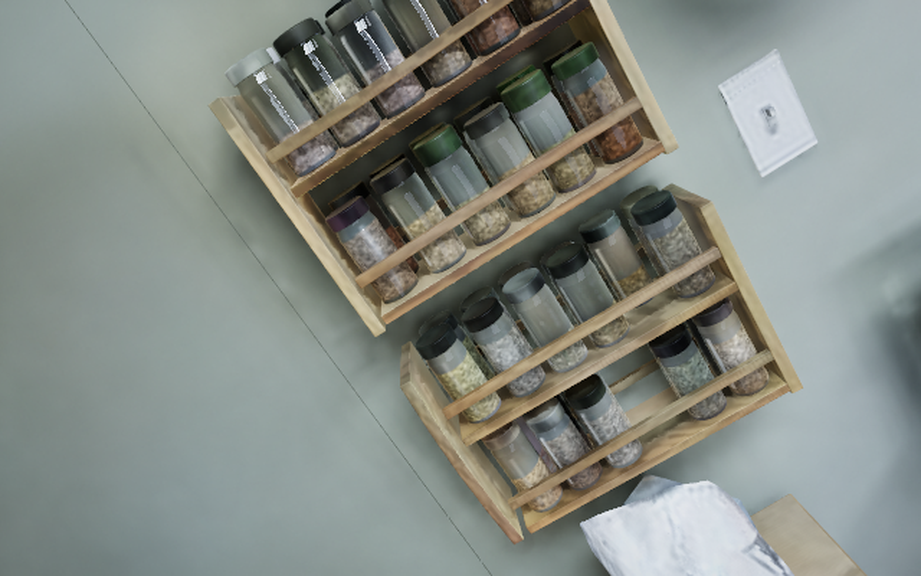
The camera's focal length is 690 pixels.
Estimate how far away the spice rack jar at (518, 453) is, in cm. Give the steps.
Physical size ≈ 3.9 cm
Edge pixels: (501, 466), (532, 445)
Size in pixels = √((532 - 501)² + (466 - 445)²) = 37 px
Distance = focal length × physical size / size in pixels = 690 × 3.9 / 37 = 72.7 cm
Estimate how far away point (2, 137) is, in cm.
64.9
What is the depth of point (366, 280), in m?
0.623
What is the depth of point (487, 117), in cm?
59.3
